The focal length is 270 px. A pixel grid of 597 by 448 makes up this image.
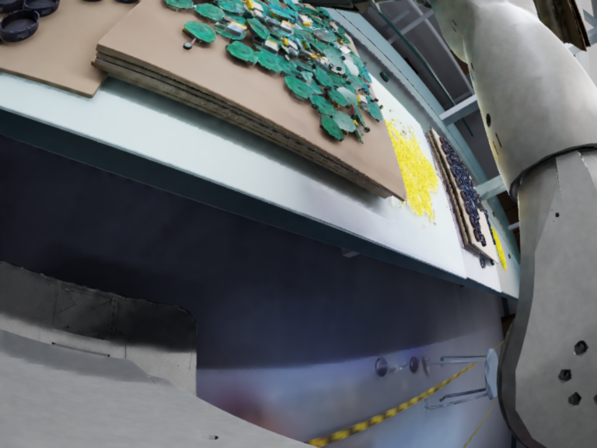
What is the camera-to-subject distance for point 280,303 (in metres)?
1.008

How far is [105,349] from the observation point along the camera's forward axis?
1.290 ft

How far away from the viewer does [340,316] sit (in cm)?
119.6

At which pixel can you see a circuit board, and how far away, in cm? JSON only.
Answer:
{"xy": [306, 76], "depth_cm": 20.4}

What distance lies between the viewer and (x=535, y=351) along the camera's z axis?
89 millimetres

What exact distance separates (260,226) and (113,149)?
3.151ft

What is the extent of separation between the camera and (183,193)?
6.80 inches

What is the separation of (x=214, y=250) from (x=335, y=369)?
718 millimetres

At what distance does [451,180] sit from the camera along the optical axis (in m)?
0.528

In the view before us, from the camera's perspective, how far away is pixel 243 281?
3.090 ft

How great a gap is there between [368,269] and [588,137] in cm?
144.7

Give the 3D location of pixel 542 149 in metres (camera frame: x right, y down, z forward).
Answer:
(0.136, -0.042, 0.105)

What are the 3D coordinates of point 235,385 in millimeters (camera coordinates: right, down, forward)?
(-204, 526, 764)

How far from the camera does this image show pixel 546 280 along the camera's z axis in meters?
0.095

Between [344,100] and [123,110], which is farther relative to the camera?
[344,100]

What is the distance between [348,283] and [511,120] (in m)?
1.251

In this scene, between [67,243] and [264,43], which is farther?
[67,243]

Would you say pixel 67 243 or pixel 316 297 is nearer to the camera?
pixel 67 243
